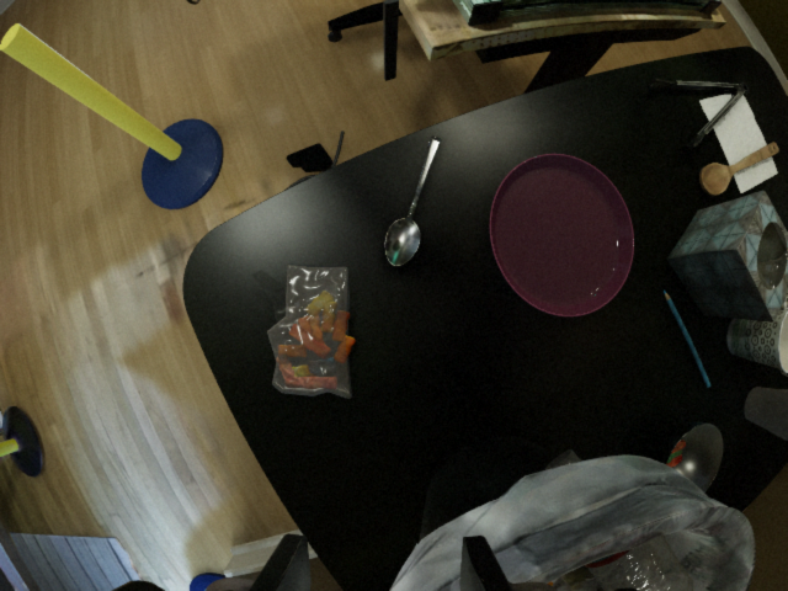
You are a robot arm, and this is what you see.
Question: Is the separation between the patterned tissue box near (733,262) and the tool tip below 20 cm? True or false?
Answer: False.

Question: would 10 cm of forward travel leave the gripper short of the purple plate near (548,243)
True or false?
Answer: True.

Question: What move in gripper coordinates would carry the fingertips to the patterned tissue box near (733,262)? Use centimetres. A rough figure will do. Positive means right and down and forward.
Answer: 38, -15, 18

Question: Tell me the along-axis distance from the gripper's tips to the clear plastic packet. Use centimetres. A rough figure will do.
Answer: 27

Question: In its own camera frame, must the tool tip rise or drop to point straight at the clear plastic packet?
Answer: up

